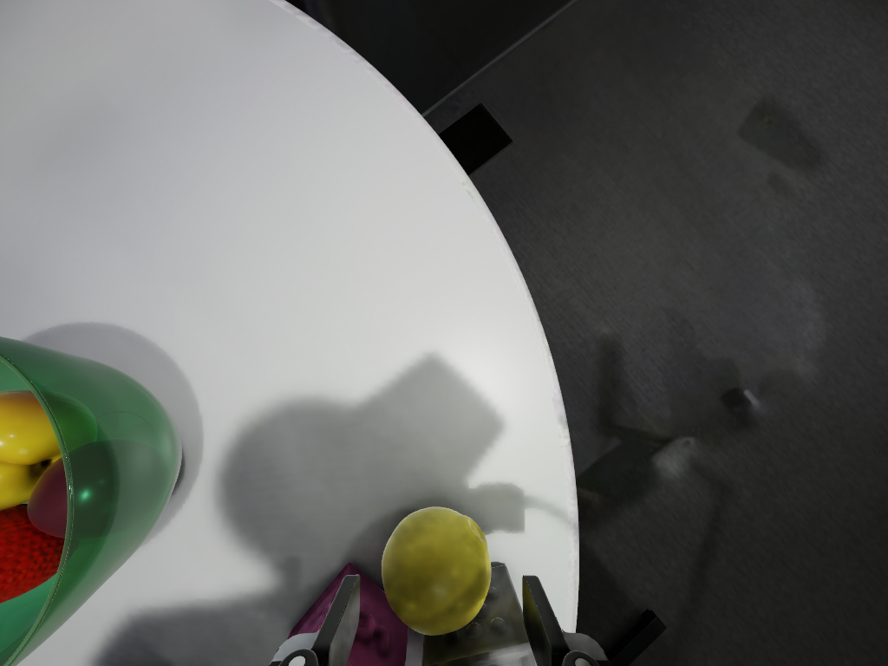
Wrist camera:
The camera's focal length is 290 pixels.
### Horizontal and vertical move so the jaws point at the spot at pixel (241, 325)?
Move 5.4 in left and 5.1 in up.

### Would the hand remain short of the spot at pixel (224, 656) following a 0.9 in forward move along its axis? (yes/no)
yes

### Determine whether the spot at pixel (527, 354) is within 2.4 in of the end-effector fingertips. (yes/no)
no

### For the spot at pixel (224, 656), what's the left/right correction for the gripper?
5.4 in left or so.

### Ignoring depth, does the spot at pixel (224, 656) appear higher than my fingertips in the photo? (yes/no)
No.

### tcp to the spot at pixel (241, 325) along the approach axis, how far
Looks like 1.9 in.

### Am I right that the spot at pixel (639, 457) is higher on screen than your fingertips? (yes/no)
Yes.

